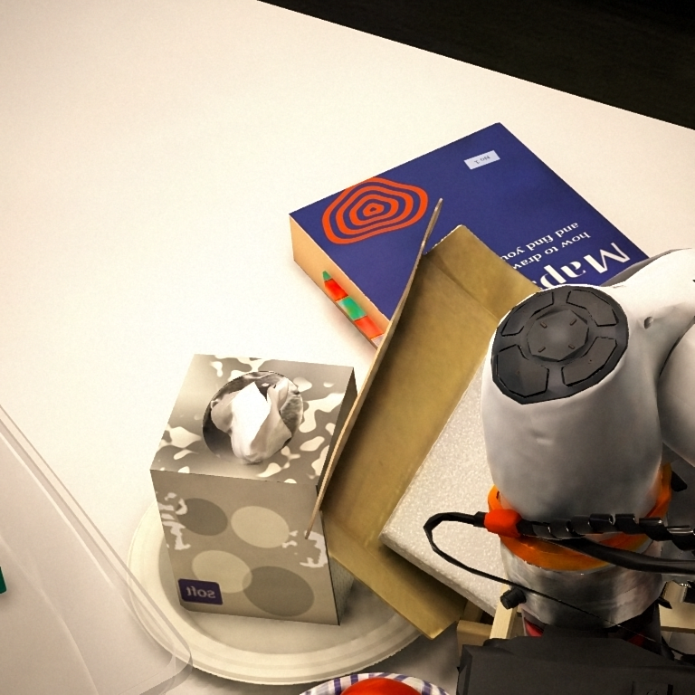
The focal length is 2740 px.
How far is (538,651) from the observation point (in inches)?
55.89

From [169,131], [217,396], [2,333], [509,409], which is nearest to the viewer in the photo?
[509,409]

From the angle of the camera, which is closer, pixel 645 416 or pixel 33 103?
pixel 645 416

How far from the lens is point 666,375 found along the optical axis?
137.7cm

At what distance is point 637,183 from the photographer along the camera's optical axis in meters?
2.092

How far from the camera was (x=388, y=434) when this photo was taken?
1.758m

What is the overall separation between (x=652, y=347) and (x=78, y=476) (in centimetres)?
66.4

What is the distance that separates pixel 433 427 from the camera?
1788mm

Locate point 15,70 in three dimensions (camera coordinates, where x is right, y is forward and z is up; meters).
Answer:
(-0.277, 2.288, 0.232)

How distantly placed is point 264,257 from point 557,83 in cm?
145.3

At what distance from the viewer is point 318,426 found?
1740mm

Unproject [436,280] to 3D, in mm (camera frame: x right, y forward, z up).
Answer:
(60, 1855, 46)

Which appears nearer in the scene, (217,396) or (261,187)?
(217,396)

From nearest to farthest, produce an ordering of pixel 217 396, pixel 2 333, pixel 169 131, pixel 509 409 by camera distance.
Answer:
1. pixel 509 409
2. pixel 217 396
3. pixel 2 333
4. pixel 169 131

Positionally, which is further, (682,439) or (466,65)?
(466,65)

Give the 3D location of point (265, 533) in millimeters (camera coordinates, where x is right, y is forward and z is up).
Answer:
(-52, 1743, -118)

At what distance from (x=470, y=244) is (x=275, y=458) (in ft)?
0.806

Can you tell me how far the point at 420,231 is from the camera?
2.008 m

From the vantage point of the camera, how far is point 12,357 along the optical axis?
2023 millimetres

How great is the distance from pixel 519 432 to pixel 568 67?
7.206 feet

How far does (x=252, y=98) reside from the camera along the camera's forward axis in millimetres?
2224

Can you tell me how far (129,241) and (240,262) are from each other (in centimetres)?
9.4

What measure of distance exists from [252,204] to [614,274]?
0.322m
